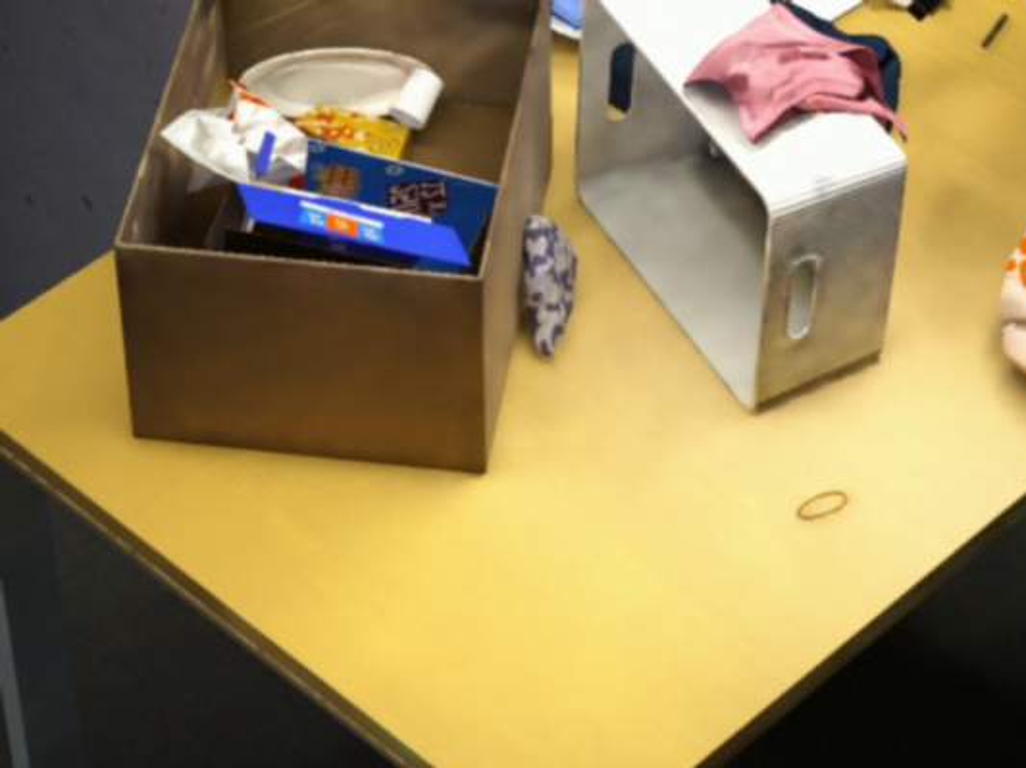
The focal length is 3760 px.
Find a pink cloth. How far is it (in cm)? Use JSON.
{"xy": [792, 72], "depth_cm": 368.4}
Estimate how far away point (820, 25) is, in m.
4.15
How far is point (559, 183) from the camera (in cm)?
403.1
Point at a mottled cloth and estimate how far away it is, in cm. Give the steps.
Pixel: (547, 268)
Opposite edges: (549, 219), (549, 353)
Size in pixels = 353 - 219 = 134 px
Real size ≈ 13.9 cm
Depth = focal length × real size / size in pixels = 3760 × 13.9 / 134 = 390.0 cm
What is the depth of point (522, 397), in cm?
380.3
